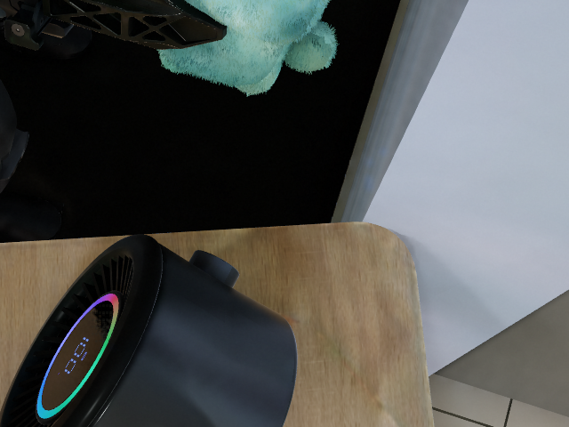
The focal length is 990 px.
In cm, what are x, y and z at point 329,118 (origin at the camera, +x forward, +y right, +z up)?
(150.9, 6.8, 14.4)

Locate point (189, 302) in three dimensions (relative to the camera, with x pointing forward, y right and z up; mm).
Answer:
(492, -47, -44)

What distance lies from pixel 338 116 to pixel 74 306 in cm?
98.1

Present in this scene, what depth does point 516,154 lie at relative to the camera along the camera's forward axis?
1.623ft

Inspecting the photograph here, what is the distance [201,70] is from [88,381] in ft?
0.499

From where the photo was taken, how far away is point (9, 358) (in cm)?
64.2

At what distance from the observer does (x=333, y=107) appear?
151.5cm

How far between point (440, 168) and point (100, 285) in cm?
19.9

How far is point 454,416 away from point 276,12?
1.082 meters

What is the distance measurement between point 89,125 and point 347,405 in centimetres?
94.1

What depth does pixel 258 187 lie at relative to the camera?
147.4 cm

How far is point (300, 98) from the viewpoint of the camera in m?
1.516

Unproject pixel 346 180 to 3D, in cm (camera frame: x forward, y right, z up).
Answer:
(138.1, 8.6, 4.6)

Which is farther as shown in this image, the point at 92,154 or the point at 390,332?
the point at 92,154

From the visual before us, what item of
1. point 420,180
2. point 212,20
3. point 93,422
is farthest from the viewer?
point 420,180

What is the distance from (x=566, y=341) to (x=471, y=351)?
0.197m

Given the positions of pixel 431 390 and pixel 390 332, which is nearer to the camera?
pixel 390 332

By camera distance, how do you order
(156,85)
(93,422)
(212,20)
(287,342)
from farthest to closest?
1. (156,85)
2. (287,342)
3. (93,422)
4. (212,20)

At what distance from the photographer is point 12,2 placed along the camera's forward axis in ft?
1.438

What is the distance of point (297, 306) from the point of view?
2.168 ft

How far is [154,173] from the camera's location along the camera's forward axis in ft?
4.829

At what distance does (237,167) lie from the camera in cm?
148.1
